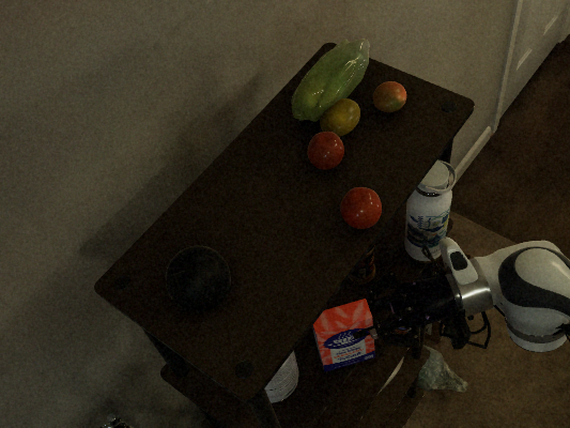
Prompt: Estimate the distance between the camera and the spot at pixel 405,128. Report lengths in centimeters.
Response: 103.0

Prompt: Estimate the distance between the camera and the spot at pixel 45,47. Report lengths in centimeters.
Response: 84.2

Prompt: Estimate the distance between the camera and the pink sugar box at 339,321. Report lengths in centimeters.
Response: 103.7

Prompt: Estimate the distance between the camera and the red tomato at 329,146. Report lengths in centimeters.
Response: 96.1

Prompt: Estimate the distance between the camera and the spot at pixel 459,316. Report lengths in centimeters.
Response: 109.2

